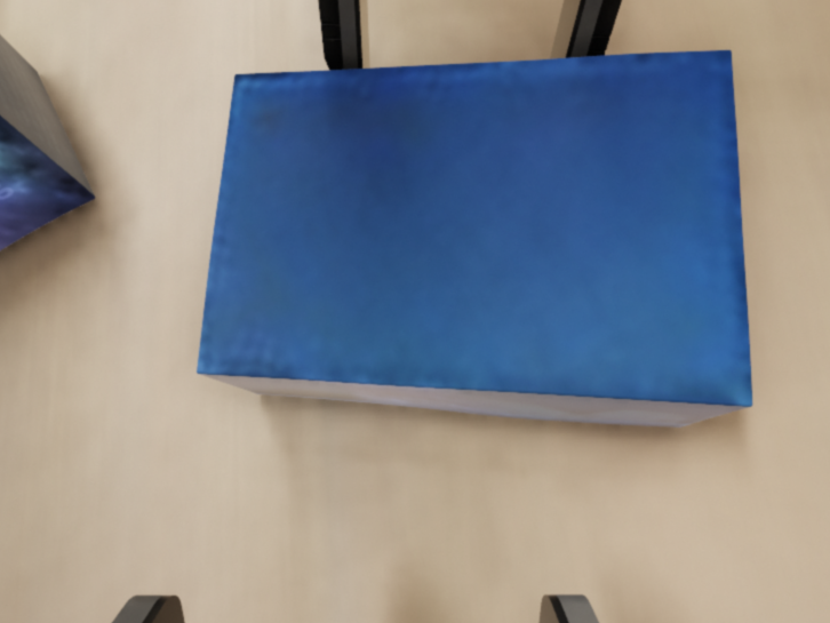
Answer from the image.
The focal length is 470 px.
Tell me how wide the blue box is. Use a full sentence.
The blue box is approximately 155 millimetres in width.

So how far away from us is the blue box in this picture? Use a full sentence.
The blue box lies at roughly 135 millimetres from the camera.

